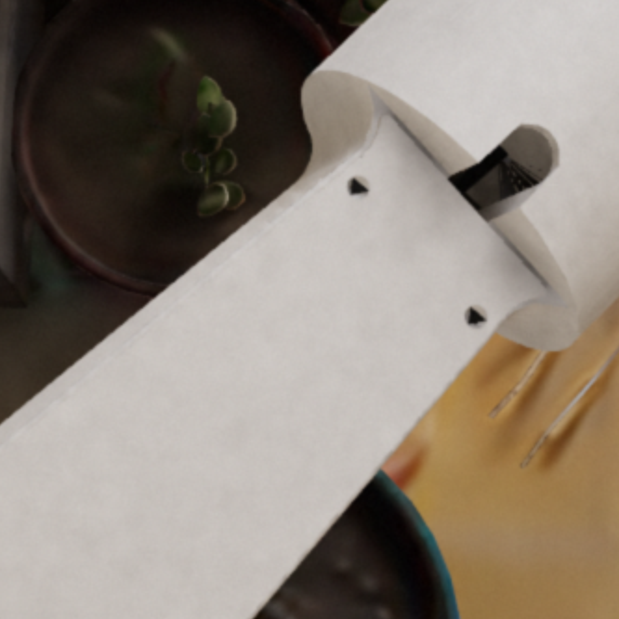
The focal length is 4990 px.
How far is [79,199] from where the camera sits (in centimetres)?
158.4

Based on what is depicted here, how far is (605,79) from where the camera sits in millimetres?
856

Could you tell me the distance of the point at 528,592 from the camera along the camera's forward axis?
1622 millimetres

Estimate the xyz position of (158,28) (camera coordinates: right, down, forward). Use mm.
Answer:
(-48, -89, 1590)

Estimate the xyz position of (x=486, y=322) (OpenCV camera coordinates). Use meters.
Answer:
(0.030, 0.002, 0.859)

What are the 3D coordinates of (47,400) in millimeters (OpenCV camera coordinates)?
(-44, 15, 845)

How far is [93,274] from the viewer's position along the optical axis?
5.150ft

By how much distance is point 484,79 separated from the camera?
2.800 ft

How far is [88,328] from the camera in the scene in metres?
1.642

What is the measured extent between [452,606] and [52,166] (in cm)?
19.6

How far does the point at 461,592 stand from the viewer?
63.89 inches

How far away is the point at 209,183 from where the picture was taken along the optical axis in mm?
1581

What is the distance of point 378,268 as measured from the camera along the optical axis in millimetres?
855
